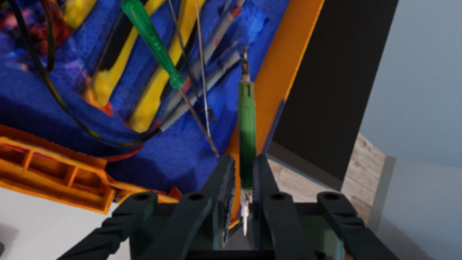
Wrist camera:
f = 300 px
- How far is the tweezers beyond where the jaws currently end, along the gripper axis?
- 67 mm
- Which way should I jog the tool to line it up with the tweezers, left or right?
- Left
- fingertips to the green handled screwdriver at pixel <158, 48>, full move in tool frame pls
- 63 mm to the left, 79 mm up, 41 mm forward
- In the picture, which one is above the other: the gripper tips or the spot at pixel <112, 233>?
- The gripper tips
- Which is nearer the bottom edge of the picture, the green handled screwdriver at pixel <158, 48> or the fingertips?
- The fingertips
